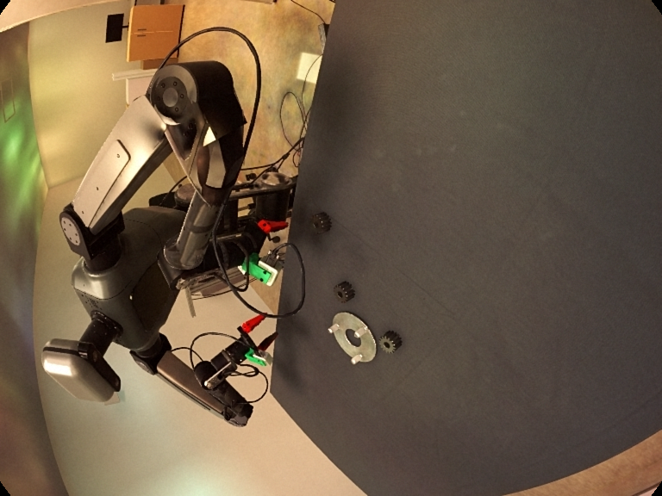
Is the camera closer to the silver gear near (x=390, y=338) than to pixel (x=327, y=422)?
Yes.
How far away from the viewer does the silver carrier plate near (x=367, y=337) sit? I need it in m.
Maybe 0.591 m.
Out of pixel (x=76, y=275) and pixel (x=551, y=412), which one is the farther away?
Looks like pixel (x=76, y=275).
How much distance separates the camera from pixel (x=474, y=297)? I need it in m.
Roughly 0.386 m from the viewpoint.
